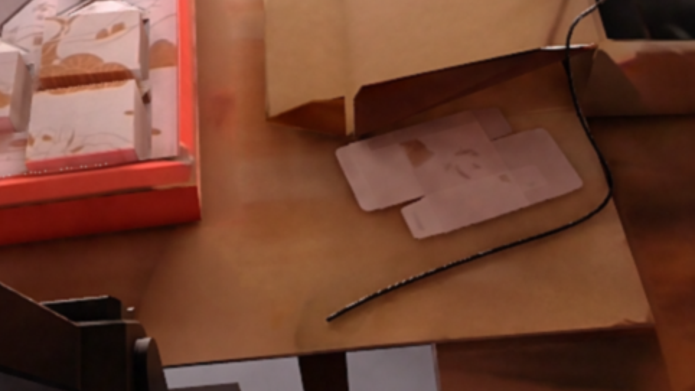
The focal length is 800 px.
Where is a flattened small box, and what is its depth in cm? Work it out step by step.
Location: (463, 179)
Endpoints: (357, 199), (554, 142)
Span in the image = sqrt((554 - 357)^2 + (199 - 142)^2) = 205 px
Physical span: about 19.4 cm
Depth = focal length * physical span / span in the image = 800 * 19.4 / 205 = 75.7 cm
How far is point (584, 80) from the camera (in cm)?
75.5
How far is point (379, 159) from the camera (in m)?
0.729
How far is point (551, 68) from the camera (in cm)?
82.2
